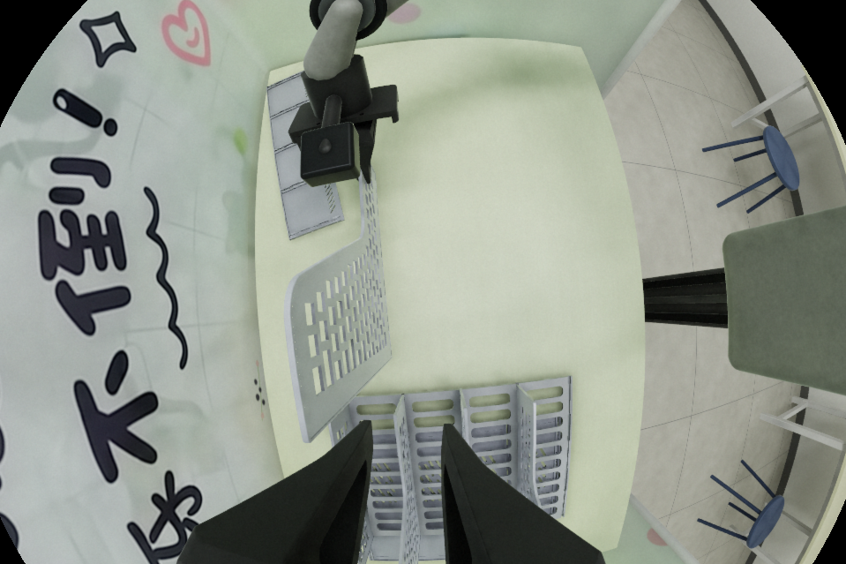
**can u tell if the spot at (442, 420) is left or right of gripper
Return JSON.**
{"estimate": "right"}

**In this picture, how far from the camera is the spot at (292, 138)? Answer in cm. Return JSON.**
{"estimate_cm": 24.2}

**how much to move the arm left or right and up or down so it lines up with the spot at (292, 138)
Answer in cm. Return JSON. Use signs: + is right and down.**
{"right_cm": -11.5, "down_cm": -14.3}

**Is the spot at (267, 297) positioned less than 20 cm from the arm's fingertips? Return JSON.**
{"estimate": false}

